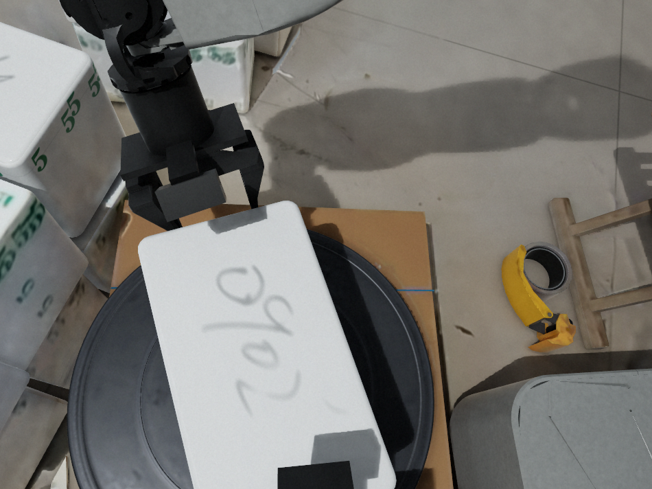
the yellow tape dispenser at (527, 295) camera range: 30.6 inches
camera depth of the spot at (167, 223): 17.3 inches
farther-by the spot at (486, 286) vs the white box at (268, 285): 16.3 inches
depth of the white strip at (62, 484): 25.9 inches
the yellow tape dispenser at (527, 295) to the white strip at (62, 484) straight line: 27.6 inches
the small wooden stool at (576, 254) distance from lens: 33.6 inches
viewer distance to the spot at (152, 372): 21.8 inches
